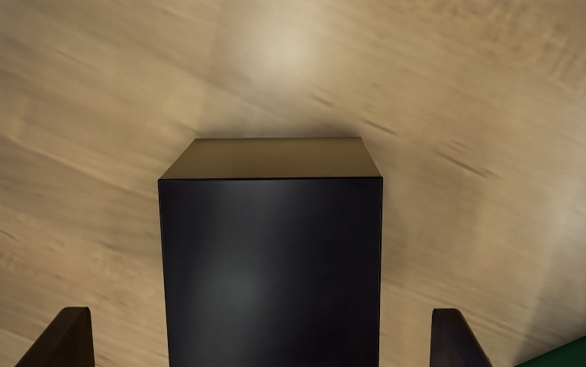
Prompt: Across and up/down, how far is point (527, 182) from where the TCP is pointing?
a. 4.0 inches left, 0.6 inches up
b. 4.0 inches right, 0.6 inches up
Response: b. 4.0 inches right, 0.6 inches up

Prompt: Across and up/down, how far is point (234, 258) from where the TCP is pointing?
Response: 0.4 inches left, 0.4 inches up

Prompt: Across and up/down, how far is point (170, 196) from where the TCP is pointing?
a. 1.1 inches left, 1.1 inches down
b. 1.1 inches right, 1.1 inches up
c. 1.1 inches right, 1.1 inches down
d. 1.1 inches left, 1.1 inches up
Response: d. 1.1 inches left, 1.1 inches up

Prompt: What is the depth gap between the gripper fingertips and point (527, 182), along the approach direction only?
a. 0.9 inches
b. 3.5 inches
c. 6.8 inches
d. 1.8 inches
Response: b. 3.5 inches

